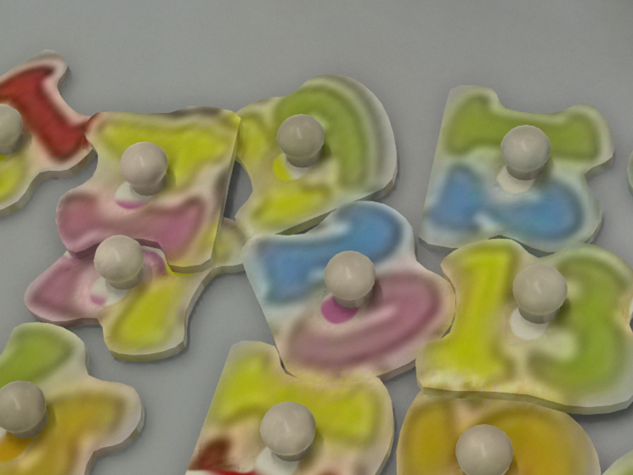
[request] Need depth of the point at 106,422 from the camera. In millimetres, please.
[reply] Roughly 280 mm.
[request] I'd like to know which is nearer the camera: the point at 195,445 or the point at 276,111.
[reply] The point at 195,445.
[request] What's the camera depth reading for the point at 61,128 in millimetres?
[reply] Roughly 332 mm.
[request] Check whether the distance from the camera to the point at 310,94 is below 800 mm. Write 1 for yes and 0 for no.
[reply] 1
